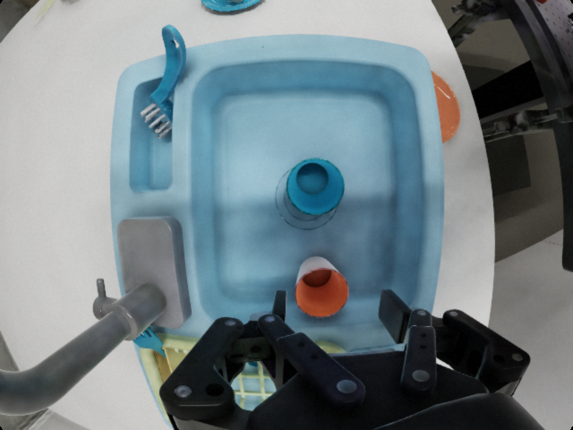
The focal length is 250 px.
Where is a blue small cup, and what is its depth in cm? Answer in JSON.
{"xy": [315, 185], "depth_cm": 21.6}
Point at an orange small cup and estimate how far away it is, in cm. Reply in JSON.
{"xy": [314, 274], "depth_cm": 22.0}
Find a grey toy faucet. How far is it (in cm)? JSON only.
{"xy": [143, 303], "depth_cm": 12.8}
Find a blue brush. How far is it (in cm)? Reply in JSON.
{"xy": [175, 61], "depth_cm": 14.4}
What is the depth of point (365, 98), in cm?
20.6
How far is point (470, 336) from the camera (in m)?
0.08
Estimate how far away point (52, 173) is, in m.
0.26
